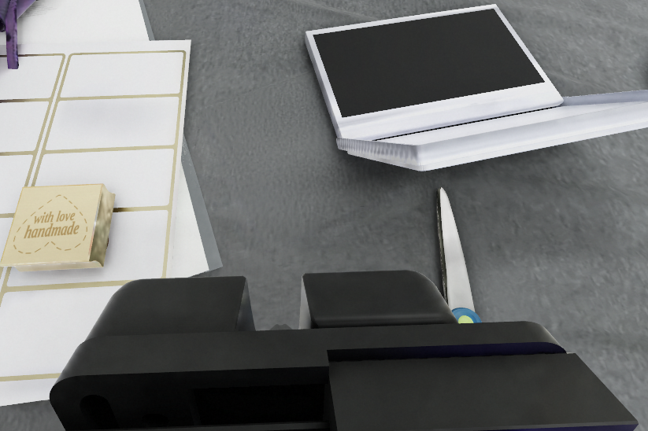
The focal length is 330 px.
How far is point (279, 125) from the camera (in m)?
0.271
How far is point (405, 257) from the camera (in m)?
0.226
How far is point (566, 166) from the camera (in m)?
0.260
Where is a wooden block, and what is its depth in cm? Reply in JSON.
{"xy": [52, 226], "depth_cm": 20.1}
